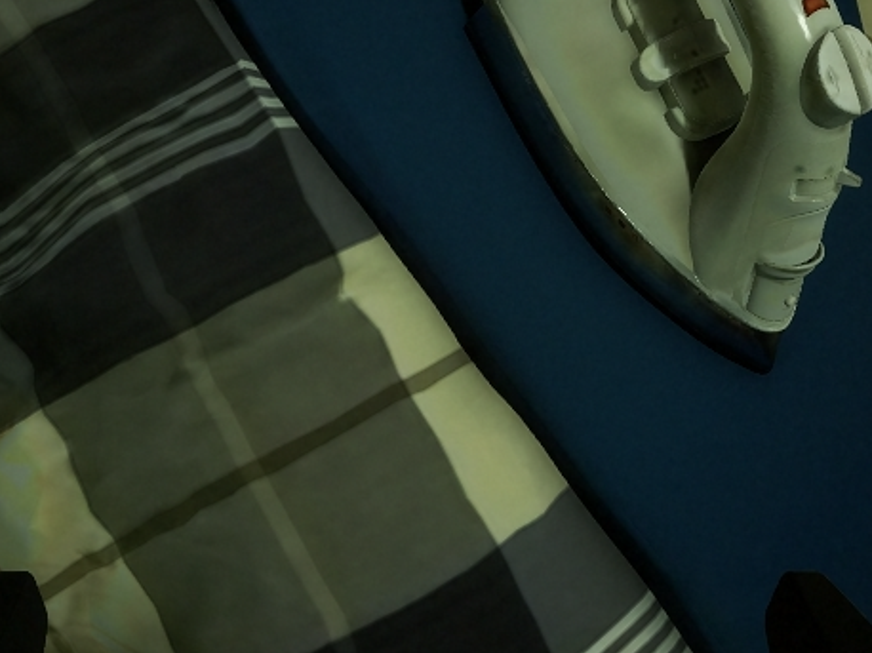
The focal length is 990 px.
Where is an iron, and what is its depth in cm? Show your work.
Pixel: (640, 71)
Edges: (544, 177), (833, 1)
Apparent size = sqrt((833 - 544)^2 + (177 - 1)^2) = 338 px
Physical size ≈ 13.6 cm
Distance = focal length * physical size / apparent size = 990 * 13.6 / 338 = 39.8 cm
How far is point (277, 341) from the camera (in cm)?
43.8
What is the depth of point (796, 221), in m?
0.389
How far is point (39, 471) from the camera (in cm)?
45.2
